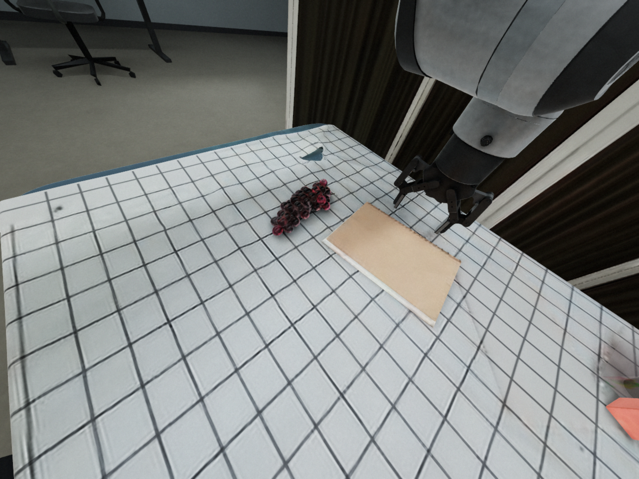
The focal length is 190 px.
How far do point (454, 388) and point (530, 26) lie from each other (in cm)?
34.6

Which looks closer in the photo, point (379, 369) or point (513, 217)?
point (379, 369)

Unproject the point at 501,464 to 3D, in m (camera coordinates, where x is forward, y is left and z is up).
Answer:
(0.204, -0.196, -0.241)

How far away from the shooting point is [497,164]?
25.4cm

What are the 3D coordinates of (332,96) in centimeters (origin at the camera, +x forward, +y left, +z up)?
(74.2, -5.2, 55.9)

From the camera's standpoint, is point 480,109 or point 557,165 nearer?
point 480,109

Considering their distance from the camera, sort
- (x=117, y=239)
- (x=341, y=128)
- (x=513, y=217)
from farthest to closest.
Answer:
(x=341, y=128), (x=513, y=217), (x=117, y=239)

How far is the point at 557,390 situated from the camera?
25.6cm

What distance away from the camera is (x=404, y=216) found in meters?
0.412

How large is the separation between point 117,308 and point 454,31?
435 mm

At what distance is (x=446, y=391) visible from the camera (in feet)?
0.768

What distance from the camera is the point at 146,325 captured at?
22.3 cm

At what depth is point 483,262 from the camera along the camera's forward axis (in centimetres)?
37.2

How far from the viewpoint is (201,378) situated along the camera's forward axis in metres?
0.204

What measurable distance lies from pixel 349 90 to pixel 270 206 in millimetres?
656

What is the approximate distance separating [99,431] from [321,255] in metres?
0.290

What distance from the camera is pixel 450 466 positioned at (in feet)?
0.644
